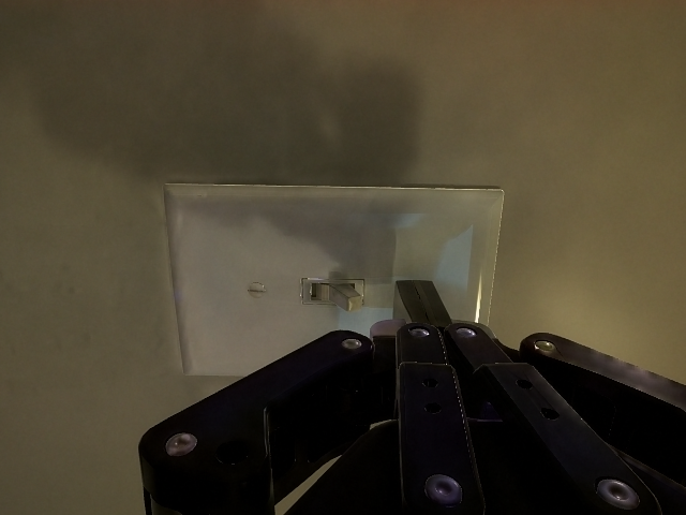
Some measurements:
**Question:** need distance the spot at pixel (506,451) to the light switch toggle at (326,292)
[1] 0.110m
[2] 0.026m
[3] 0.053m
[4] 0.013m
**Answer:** 1

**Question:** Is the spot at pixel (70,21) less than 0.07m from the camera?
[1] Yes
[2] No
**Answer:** 2

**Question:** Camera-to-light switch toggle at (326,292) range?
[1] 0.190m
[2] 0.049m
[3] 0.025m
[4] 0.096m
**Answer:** 1

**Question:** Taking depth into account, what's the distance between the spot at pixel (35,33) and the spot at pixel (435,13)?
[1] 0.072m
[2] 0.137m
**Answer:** 2

